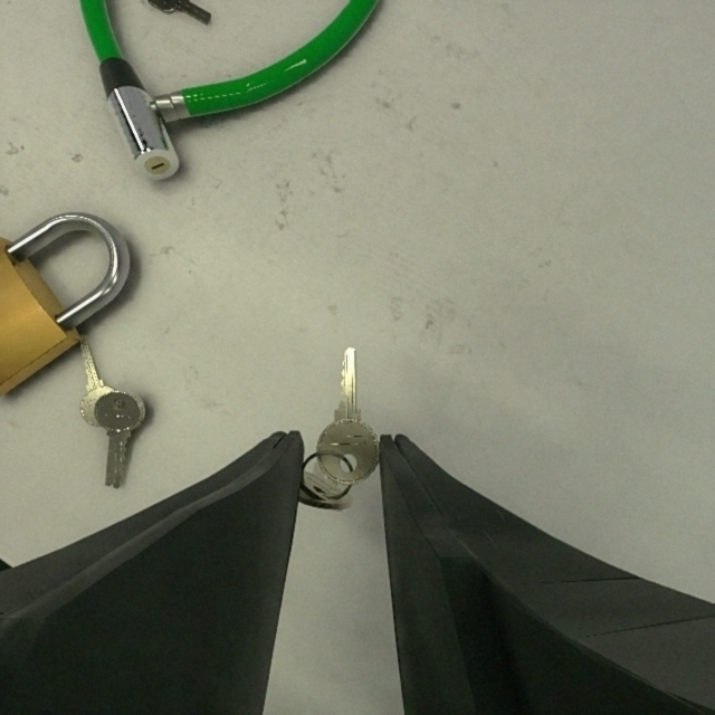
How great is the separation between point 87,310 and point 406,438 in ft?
0.588

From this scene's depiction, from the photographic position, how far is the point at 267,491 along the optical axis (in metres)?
0.072

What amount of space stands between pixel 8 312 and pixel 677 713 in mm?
251

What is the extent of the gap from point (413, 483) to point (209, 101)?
0.228 meters

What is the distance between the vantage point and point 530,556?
1.69 inches

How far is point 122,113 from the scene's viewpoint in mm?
187

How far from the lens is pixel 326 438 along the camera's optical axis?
0.381ft

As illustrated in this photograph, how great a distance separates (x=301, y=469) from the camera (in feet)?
0.369

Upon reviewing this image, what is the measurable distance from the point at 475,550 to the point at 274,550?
0.051 meters

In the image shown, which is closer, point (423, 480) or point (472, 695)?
point (472, 695)

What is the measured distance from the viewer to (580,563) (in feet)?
0.134

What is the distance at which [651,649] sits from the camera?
2.3cm

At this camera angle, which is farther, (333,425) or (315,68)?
(315,68)

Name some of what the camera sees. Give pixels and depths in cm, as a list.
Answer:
- green cable lock (146, 133): 18.6 cm
- silver keys (103, 409): 18.0 cm
- brass padlock (29, 340): 18.0 cm

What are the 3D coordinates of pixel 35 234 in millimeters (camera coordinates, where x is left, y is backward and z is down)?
(168, -188, -64)

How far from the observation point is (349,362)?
0.121m

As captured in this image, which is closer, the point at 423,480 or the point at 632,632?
the point at 632,632

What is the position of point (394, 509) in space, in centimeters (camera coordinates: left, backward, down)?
(-0.8, -7.5, 3.1)
